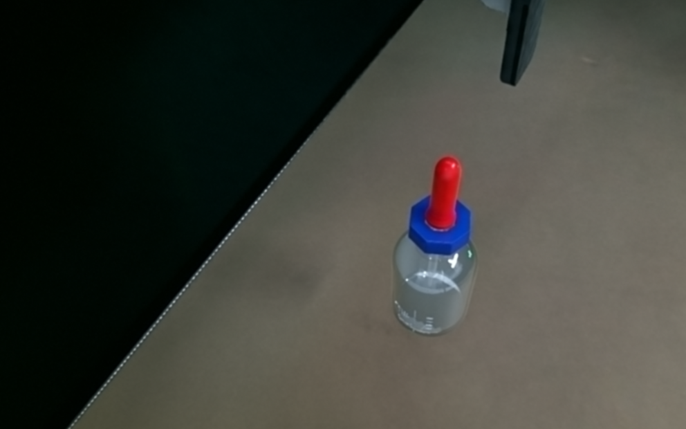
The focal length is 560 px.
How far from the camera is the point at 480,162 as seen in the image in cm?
47.9

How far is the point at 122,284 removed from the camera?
42.3 cm

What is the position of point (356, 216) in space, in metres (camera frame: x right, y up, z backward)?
(0.011, -0.002, -0.456)

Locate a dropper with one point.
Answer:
(446, 194)

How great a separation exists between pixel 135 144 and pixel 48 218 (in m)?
0.074

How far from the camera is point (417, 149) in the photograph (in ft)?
1.626

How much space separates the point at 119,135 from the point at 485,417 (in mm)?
297

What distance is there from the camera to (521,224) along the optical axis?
436 mm

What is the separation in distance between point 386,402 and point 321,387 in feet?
0.148

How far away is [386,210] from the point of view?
17.99 inches

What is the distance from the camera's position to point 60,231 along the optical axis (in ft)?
1.169

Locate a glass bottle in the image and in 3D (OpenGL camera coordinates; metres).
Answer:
(444, 297), at (0.062, -0.050, -0.335)

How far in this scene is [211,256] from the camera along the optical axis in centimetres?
44.8

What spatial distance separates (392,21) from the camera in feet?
2.201

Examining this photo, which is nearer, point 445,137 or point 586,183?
point 586,183

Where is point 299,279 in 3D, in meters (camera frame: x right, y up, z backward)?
(-0.033, -0.050, -0.424)

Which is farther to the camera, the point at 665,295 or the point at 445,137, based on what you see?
the point at 445,137

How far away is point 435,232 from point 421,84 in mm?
276
